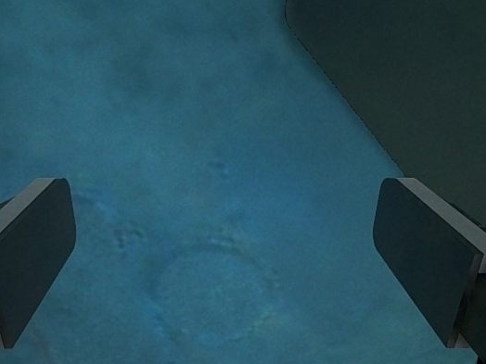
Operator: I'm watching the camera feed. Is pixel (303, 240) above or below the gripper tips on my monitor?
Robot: below
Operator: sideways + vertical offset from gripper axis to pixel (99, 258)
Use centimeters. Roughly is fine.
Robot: left: 7, down: 9
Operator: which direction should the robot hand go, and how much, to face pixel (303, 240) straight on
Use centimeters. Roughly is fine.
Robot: right: 5, down: 8
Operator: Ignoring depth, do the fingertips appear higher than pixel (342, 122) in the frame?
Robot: no
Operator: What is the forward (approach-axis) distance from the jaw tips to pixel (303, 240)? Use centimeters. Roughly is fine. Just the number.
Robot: 10
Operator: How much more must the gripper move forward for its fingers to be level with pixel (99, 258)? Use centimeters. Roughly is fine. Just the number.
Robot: 9
